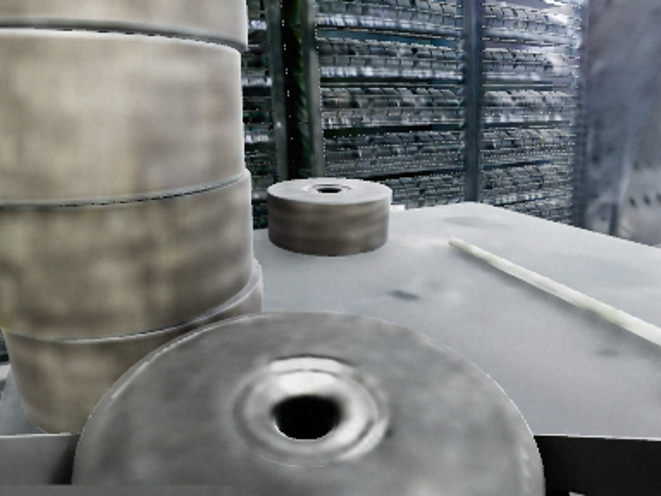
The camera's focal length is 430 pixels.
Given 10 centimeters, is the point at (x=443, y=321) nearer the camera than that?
nope
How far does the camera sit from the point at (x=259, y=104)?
It's 115.7 centimeters away.
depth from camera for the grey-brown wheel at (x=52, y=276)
Somewhere near 11.2 centimeters.
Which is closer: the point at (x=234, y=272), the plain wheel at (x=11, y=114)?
the plain wheel at (x=11, y=114)
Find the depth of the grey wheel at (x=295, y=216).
30.7 centimeters or so.
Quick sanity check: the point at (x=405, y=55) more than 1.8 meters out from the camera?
nope
